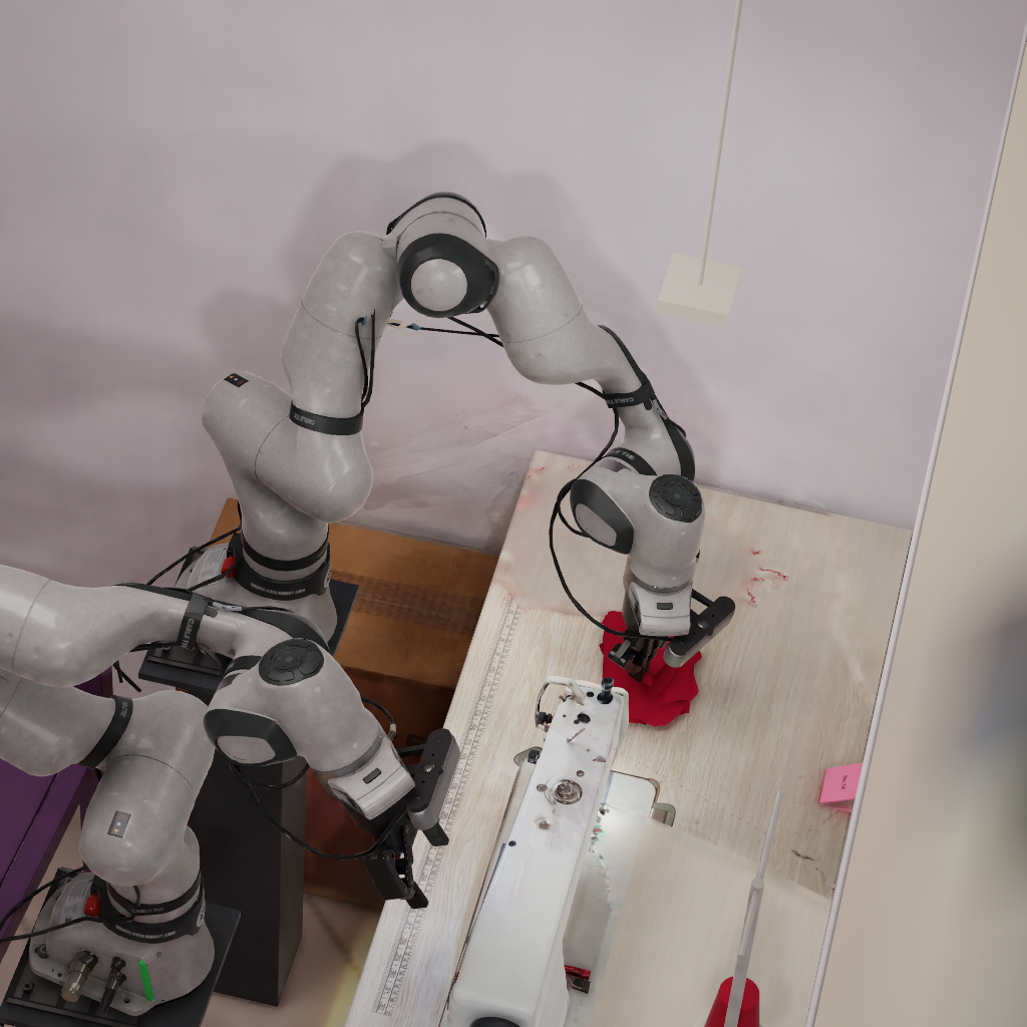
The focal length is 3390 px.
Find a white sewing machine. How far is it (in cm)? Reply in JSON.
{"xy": [539, 905], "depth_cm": 400.4}
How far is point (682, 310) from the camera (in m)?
3.77
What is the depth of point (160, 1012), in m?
4.12
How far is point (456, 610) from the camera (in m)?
4.88
